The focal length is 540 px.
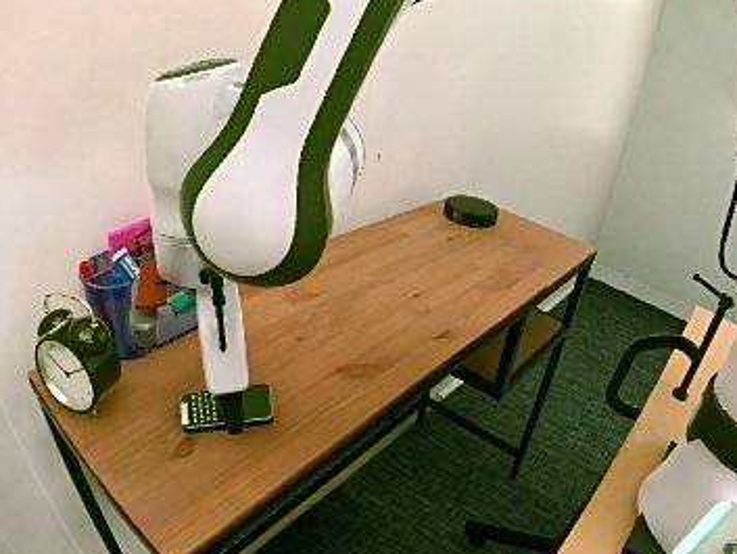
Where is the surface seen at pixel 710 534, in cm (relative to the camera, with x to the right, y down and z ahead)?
(26.9, 20.2, 32.9)

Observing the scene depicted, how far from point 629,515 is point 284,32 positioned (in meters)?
0.474

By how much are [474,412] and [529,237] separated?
0.793 m

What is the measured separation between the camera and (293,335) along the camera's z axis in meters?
0.706

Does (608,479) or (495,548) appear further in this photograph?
(495,548)

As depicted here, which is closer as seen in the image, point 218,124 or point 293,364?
point 218,124

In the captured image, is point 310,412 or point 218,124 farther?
point 310,412

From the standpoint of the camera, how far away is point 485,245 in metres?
1.015

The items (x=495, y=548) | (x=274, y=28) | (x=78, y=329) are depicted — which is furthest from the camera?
(x=495, y=548)

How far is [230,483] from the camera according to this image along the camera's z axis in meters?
0.483

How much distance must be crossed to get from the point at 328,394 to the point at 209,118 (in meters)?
0.350

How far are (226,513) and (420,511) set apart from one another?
98.8 cm

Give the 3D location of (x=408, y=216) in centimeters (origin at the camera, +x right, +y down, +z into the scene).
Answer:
(8.0, -12.5, 110.5)

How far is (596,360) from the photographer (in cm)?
198.3

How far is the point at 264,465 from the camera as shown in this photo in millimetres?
508

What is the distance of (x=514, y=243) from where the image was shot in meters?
1.041

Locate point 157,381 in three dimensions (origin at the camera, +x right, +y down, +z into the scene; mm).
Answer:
(-256, 116, 604)

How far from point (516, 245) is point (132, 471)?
0.807m

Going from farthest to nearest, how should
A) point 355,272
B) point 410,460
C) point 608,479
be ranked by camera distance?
1. point 410,460
2. point 355,272
3. point 608,479

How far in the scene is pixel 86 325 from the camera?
1.662 feet

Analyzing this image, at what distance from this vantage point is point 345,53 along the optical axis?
0.892ft

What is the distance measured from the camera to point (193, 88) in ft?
1.188

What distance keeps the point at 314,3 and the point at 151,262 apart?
317 millimetres
